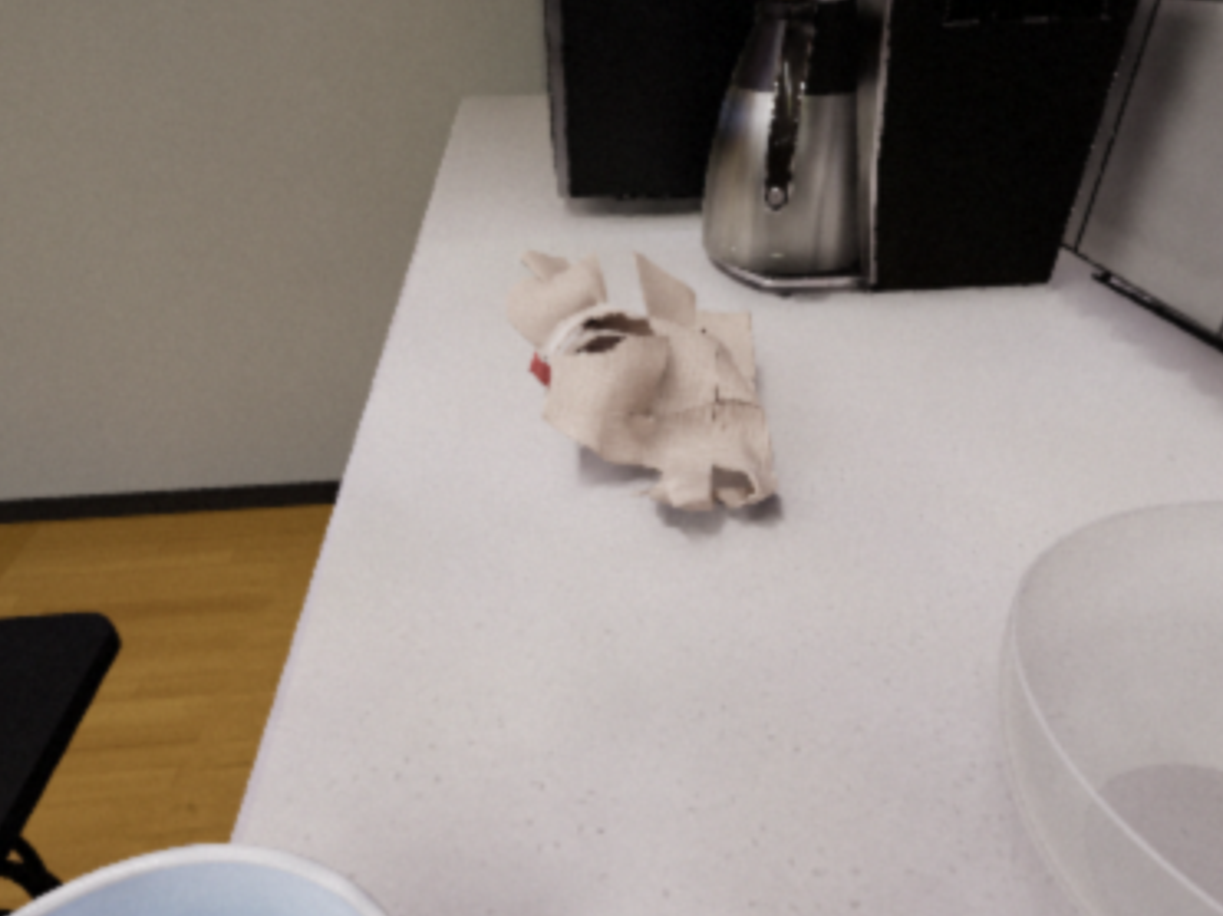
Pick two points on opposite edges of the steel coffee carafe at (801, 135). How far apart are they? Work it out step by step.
Real size ≈ 11.5 cm
Endpoints: (715, 135), (857, 135)
Apparent size = 857 - 715 = 142 px
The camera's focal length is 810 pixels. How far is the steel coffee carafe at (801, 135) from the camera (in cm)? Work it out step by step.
Depth = focal length · real size / apparent size = 810 · 11.5 / 142 = 65.6 cm
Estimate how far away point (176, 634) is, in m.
1.66
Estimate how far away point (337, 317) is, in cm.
173.6
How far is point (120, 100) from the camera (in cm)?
145.8
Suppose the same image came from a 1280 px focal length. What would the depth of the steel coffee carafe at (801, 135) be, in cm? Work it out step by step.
Depth = focal length · real size / apparent size = 1280 · 11.5 / 142 = 103.7 cm
